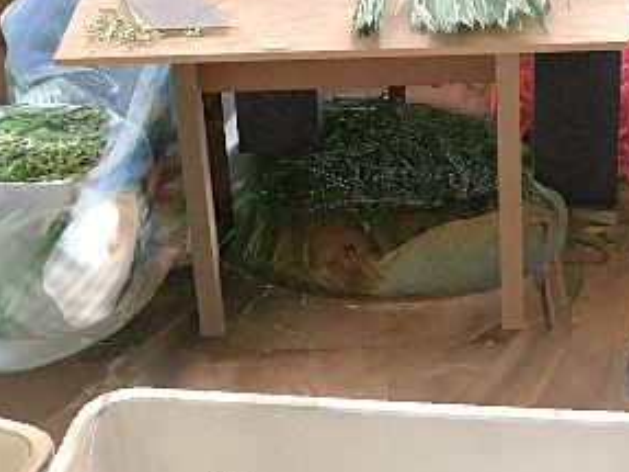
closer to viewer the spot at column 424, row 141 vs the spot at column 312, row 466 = The spot at column 312, row 466
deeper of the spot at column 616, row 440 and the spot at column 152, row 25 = The spot at column 152, row 25
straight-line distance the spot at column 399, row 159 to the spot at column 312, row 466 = 1.03 meters
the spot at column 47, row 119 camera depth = 2.68 meters
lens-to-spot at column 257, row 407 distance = 1.83 meters
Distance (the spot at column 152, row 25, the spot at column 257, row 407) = 0.75 meters
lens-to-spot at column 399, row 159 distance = 2.80 meters
